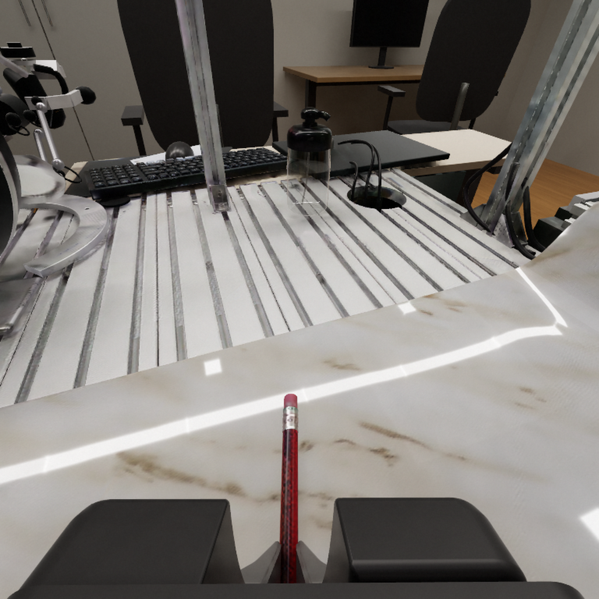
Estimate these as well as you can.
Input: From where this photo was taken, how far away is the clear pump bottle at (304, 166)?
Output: 442 mm
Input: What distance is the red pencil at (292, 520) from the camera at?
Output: 129 mm
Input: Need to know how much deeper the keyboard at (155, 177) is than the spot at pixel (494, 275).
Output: 164 mm
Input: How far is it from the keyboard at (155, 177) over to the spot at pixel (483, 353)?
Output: 556 mm
